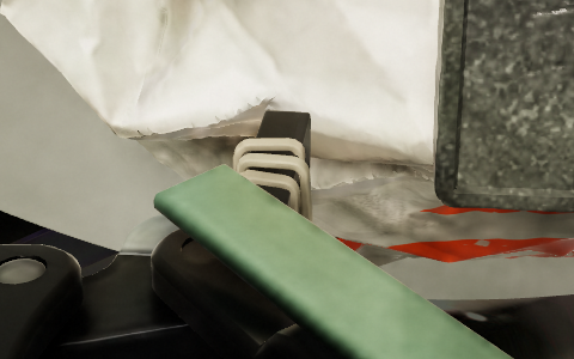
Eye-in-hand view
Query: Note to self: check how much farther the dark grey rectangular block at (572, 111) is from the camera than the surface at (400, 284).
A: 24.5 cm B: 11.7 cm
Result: B: 11.7 cm
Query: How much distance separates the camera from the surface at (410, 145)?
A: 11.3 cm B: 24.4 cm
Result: B: 24.4 cm
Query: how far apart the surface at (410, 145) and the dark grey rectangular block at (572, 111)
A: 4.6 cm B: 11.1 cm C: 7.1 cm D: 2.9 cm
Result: A: 4.6 cm
